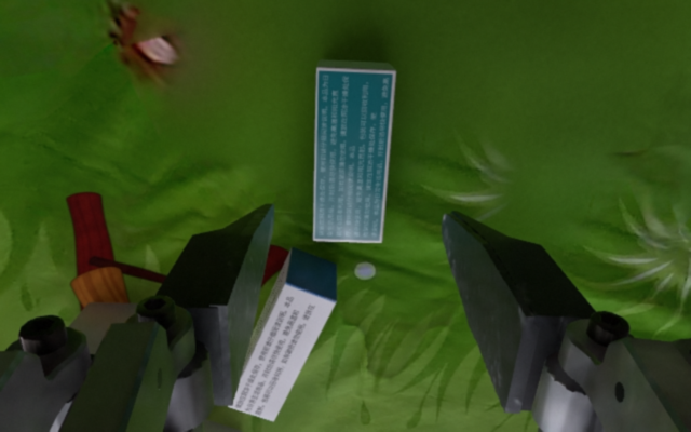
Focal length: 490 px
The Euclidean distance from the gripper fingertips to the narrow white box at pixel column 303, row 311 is 8.2cm.
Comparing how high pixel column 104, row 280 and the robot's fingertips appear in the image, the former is lower.
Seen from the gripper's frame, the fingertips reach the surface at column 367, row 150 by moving 0.5cm right, 0.4cm up and 5.4cm forward.
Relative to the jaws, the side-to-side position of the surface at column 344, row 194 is 0.3cm left.
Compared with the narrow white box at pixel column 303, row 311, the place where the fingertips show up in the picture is higher.
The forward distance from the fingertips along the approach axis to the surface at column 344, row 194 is 5.4cm.
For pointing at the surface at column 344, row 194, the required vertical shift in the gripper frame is down.
